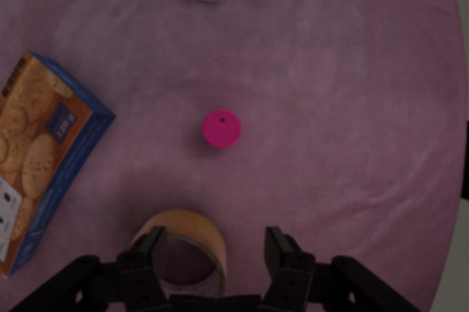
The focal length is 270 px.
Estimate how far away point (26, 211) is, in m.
0.198
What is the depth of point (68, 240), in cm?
25.4
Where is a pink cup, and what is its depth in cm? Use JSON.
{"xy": [218, 123], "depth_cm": 18.3}
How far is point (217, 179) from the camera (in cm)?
23.9
